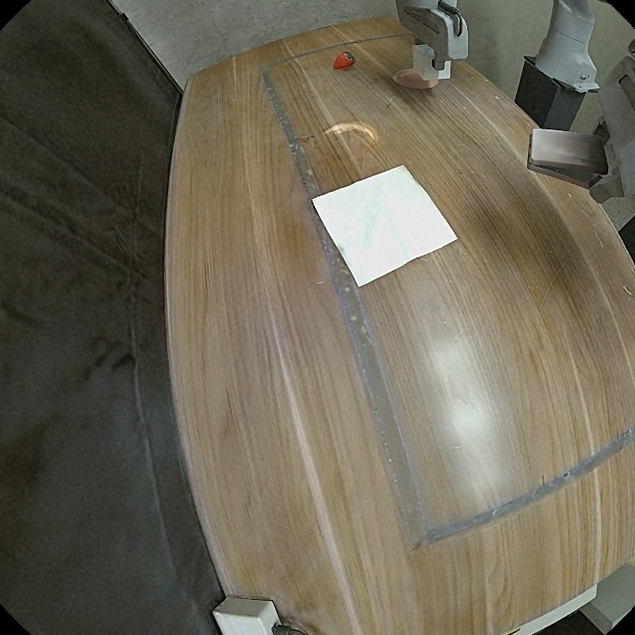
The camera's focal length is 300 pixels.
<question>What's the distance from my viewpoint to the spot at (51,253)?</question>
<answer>Roughly 0.211 m</answer>
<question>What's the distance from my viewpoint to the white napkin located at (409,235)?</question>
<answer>Roughly 0.356 m</answer>
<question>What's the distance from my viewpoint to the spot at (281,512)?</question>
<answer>Roughly 0.294 m</answer>
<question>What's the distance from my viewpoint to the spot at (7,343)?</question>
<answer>Roughly 0.150 m</answer>
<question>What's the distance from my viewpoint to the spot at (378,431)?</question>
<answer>Roughly 0.301 m</answer>
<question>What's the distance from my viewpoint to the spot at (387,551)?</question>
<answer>Roughly 0.255 m</answer>
